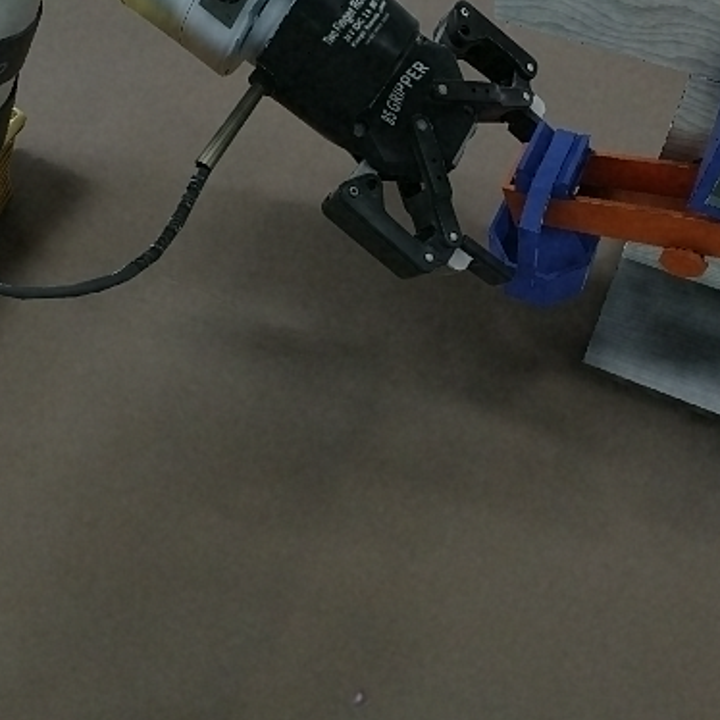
The z-distance from the camera to the spot at pixel x=143, y=56 is 54.3 cm.
Compared with the spot at pixel x=285, y=611, the spot at pixel x=52, y=102 is farther from the lens by 18.4 cm.
The real-world distance between the spot at pixel x=52, y=102 and the spot at pixel x=143, y=56 is approximately 8.3 cm.
Out of the spot at pixel x=462, y=314 and the spot at pixel x=532, y=0, the one further from the camera is the spot at pixel x=462, y=314.
The estimated depth of the spot at pixel x=484, y=439 from the camera is 35.8 cm.
